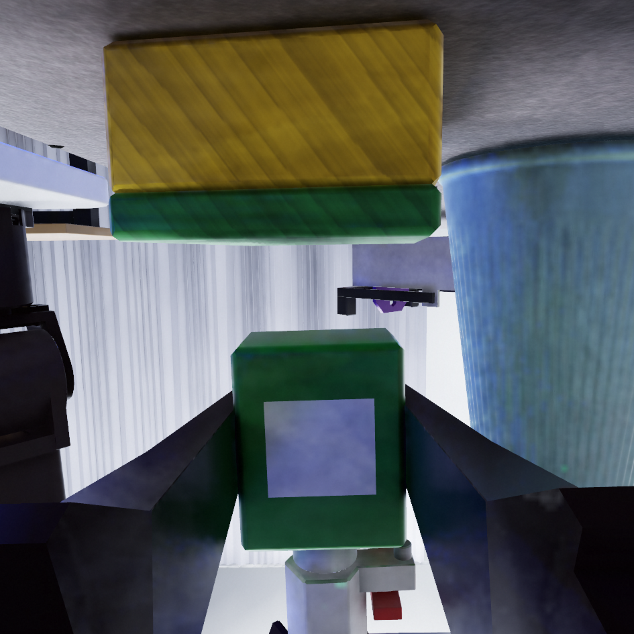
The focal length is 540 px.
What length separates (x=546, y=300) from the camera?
6.10 inches

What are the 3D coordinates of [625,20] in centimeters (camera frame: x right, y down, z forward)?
(4.0, -3.9, 7.0)

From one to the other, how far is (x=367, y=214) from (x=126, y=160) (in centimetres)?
3.4

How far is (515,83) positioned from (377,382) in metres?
0.063

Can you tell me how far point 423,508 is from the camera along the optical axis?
0.111 metres

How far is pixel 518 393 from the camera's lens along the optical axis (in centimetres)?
16.6

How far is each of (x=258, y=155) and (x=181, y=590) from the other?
7.3 cm

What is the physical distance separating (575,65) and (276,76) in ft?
0.168

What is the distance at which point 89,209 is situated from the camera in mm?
1856

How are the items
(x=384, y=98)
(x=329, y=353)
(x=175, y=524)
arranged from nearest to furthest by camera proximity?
(x=384, y=98), (x=175, y=524), (x=329, y=353)

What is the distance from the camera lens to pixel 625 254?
14.6cm

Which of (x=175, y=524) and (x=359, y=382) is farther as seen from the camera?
(x=359, y=382)

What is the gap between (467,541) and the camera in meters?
0.089

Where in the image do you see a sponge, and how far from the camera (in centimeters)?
(272, 174), 7.1 centimeters

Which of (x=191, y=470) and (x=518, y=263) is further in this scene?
(x=518, y=263)

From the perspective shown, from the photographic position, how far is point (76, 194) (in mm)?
286

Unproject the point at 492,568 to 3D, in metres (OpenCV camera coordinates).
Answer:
(0.026, 0.037, 0.080)

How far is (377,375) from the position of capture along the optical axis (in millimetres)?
116
